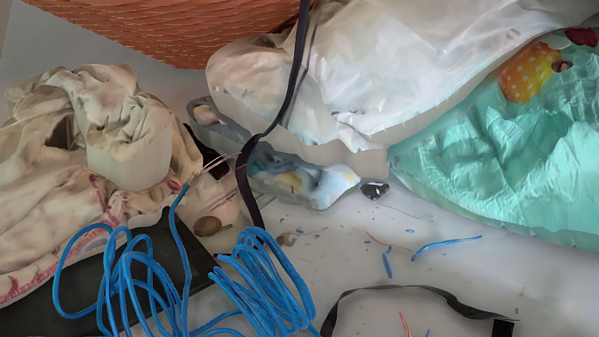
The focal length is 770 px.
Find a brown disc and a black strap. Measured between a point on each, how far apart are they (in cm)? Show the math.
Brown disc: at (203, 222), depth ~ 65.9 cm
Black strap: at (244, 159), depth ~ 66.3 cm
Gap across the image ~ 6.4 cm
Depth gap = 66.3 - 65.9 = 0.4 cm
Total distance = sqrt(gap across the image**2 + depth gap**2) = sqrt(6.4**2 + 0.4**2) = 6.4 cm
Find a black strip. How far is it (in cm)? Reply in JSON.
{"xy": [500, 325], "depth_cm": 55.0}
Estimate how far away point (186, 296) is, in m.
0.497
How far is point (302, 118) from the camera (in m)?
0.631
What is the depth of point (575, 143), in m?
0.562
